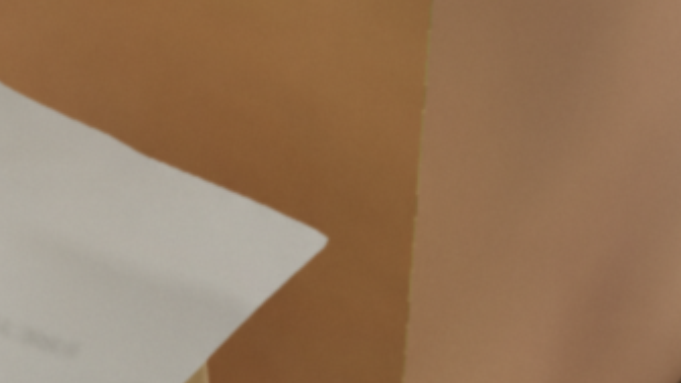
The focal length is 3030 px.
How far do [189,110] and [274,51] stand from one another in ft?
0.118

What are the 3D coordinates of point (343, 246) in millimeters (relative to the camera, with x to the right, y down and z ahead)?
(1, 14, 786)

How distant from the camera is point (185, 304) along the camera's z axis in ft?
2.167

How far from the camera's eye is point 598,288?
918 mm

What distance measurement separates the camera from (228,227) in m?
0.691

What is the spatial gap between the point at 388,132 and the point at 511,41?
0.049 m

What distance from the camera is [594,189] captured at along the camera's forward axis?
0.886m

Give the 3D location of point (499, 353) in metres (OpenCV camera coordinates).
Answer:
(0.045, 0.046, 0.854)

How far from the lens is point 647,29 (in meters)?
0.885

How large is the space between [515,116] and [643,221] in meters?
0.141

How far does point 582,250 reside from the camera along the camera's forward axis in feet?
2.929

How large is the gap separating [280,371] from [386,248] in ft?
0.190

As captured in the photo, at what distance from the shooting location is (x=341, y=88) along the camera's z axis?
76.5 cm

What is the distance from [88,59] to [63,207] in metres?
0.119

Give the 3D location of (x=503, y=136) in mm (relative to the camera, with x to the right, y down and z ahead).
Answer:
(43, -14, 806)

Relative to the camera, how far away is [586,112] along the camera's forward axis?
0.859m

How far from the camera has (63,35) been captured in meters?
0.807
